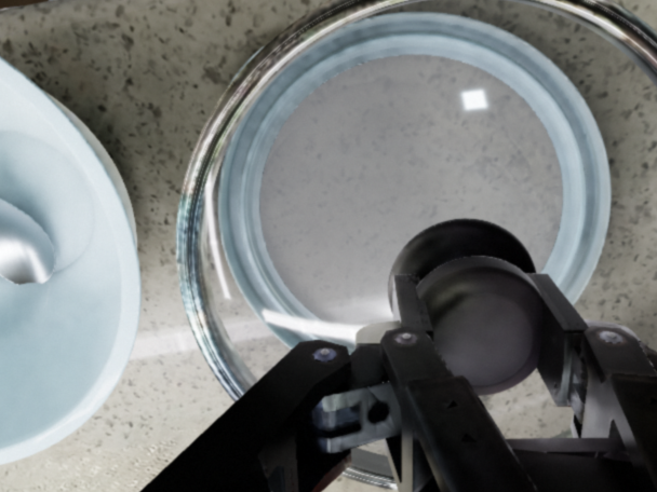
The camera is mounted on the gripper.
Which lies at the greater depth: point (115, 473) or point (63, 217)?
Answer:
Point (115, 473).
Determine whether the spoon at pixel (27, 241) is positioned farther from the camera than point (191, 259).
Answer:
Yes.
In this picture, how far from the camera is point (1, 270)? No need to be exact.
Answer:
30 cm.
Depth estimate for point (5, 111), please. No need to be exact.
Answer:
26 cm.
Point (3, 356) is less than 10 cm from camera, true?
Answer:
No.
For this image, determine the depth of point (138, 451). No need to be exact.
Answer:
34 cm.
